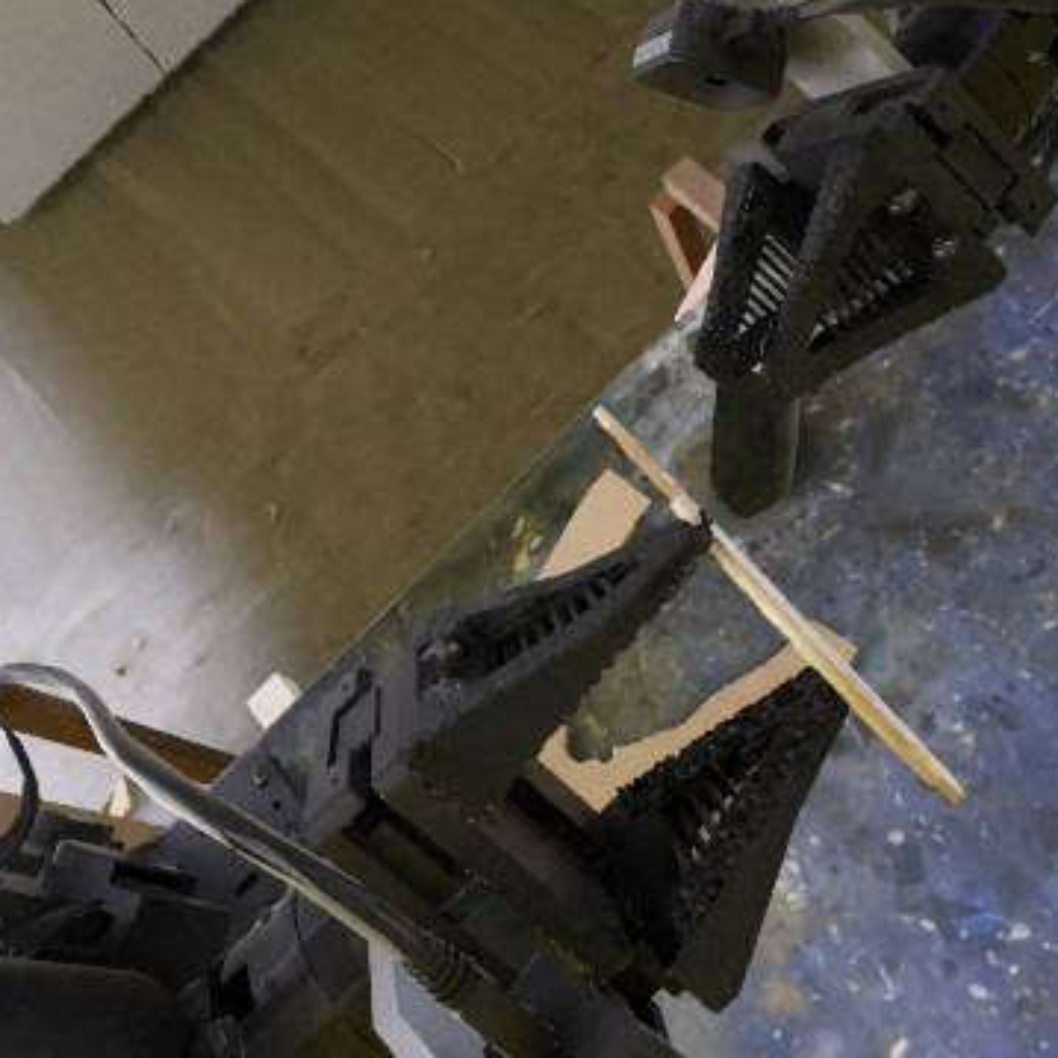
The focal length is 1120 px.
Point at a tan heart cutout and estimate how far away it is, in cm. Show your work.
Location: (947, 785)
Opposite edges: (714, 542), (958, 801)
Size in the image = √((958 - 714)² + (801 - 542)²) = 356 px
Actual size ≈ 8.6 cm
Depth = focal length · actual size / size in the image = 1120 · 8.6 / 356 = 27.1 cm
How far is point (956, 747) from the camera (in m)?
0.504
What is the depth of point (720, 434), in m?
0.589
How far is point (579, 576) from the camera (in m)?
0.265
